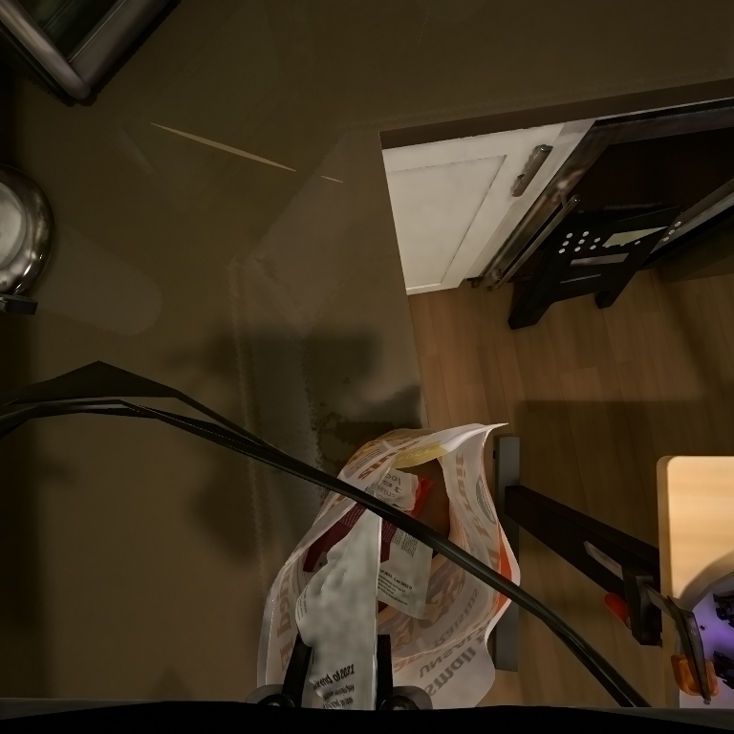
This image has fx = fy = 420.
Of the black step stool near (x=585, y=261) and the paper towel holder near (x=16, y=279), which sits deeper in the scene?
black step stool
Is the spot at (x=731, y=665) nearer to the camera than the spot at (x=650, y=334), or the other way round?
spot at (x=731, y=665)
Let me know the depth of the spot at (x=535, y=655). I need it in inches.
51.5
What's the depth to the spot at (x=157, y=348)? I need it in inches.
20.1
